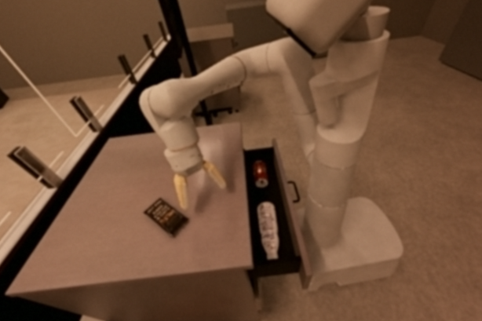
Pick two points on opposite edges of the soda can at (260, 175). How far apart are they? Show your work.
Actual size ~ 11.9 cm
Opposite edges: (258, 160), (262, 186)
Size in the image = sqrt((262 - 258)**2 + (186 - 160)**2) = 26 px
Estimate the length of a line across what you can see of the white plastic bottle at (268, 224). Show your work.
Actual size ~ 17.3 cm
Opposite edges: (265, 202), (272, 253)
Size in the image = sqrt((272 - 265)**2 + (253 - 202)**2) = 51 px
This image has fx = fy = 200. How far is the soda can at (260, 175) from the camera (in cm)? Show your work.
Distance = focal length * actual size / size in the image = 200 * 11.9 / 26 = 91.5 cm
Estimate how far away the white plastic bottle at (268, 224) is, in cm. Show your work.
Distance = focal length * actual size / size in the image = 200 * 17.3 / 51 = 67.8 cm
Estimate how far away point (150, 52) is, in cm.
189.7
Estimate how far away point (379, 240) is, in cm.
101.8
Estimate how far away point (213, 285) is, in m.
0.56
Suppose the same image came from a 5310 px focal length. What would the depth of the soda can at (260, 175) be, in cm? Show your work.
Distance = focal length * actual size / size in the image = 5310 * 11.9 / 26 = 2430.3 cm
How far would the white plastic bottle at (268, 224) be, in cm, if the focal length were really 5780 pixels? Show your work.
Distance = focal length * actual size / size in the image = 5780 * 17.3 / 51 = 1960.7 cm
